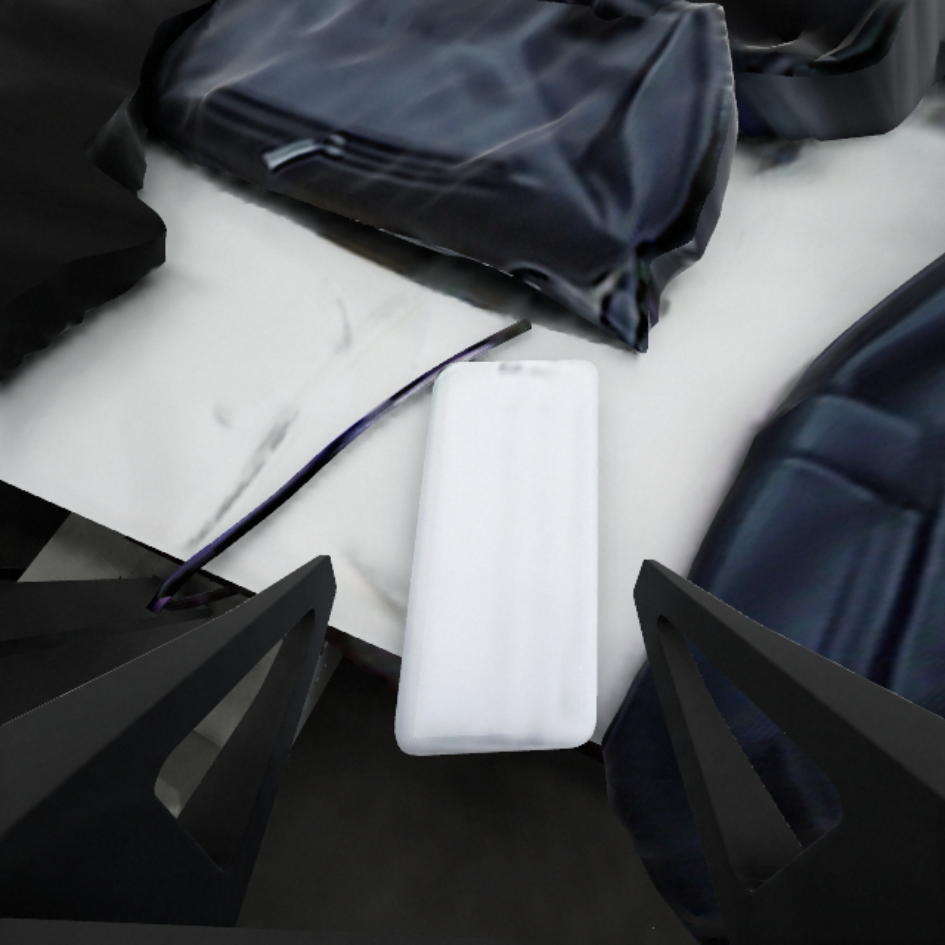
Estimate the straight-line distance from the gripper tips to the dark cord @ column 307, row 470. Tell me briefly.
0.102m.
Are the jaws nearer the spot at pixel column 873, row 436 or the spot at pixel column 468, row 107? Tell me briefly.
closer: the spot at pixel column 873, row 436
The spot at pixel column 595, row 495 right of the gripper?
Yes.
Would moving the gripper 0.03m in its pointing direction leave it still before the spot at pixel column 595, row 495?
Yes.
